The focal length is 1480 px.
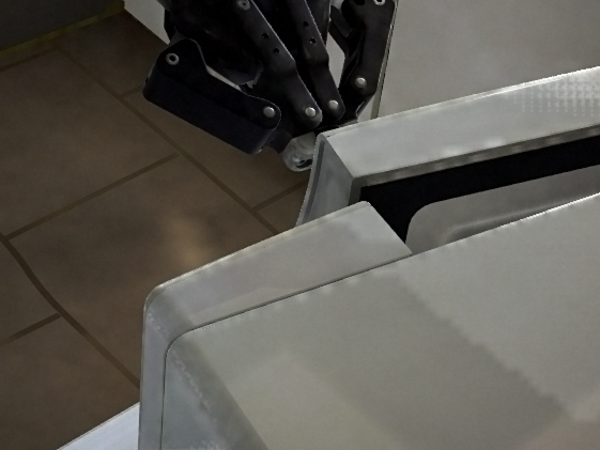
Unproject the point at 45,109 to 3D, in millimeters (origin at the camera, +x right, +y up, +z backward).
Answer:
(-389, 177, -2255)

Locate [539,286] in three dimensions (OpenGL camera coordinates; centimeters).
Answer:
(8.7, -2.2, -53.8)

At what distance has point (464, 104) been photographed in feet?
2.01

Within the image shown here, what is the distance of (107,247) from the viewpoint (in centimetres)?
204.8

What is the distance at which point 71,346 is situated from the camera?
190.6 cm

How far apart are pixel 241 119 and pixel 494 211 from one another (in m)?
0.12

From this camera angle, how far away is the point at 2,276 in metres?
1.99

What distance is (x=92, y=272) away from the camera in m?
2.01

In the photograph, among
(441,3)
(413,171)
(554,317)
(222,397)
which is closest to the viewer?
(222,397)

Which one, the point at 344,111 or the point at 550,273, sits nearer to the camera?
the point at 550,273

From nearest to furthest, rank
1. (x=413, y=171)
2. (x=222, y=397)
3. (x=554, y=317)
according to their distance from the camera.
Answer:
(x=222, y=397) < (x=554, y=317) < (x=413, y=171)

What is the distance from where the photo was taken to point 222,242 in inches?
81.89

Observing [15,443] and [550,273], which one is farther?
[15,443]

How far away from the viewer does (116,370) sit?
1.88 m

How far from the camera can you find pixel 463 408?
1.609 ft

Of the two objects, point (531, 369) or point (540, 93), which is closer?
point (531, 369)

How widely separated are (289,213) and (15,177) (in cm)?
39.9

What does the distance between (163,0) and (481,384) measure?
25.5 cm

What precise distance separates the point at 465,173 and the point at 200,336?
0.15 m

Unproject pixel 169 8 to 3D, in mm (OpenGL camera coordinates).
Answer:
(-58, 97, -660)

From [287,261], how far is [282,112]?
12.9 cm

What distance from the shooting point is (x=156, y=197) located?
213.5 centimetres

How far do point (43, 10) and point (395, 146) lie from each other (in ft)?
5.68
